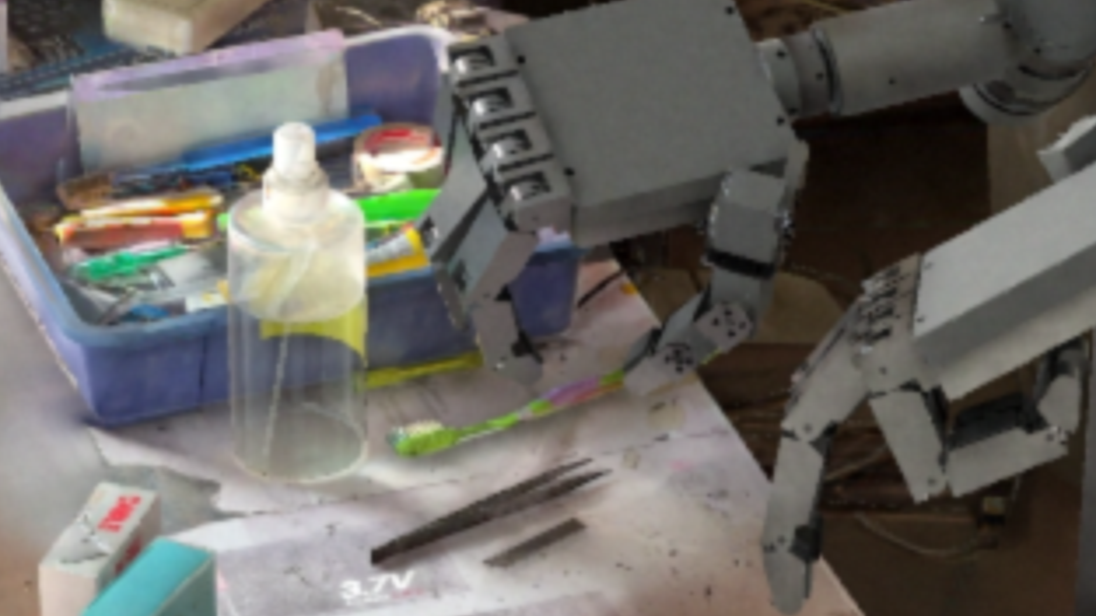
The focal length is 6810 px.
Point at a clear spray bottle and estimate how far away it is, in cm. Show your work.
Position in the image: (295, 257)
Endpoints: (228, 300), (367, 300)
Size in the image = 367 - 228 = 139 px
Actual size ≈ 6.9 cm
Depth = focal length × actual size / size in the image = 6810 × 6.9 / 139 = 338.1 cm
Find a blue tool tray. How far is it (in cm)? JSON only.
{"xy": [26, 141], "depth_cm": 360.5}
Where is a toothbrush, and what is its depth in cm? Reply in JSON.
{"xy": [411, 439], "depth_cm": 343.7}
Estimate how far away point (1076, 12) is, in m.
3.483
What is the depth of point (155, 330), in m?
3.412
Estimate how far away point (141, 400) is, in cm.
345.1
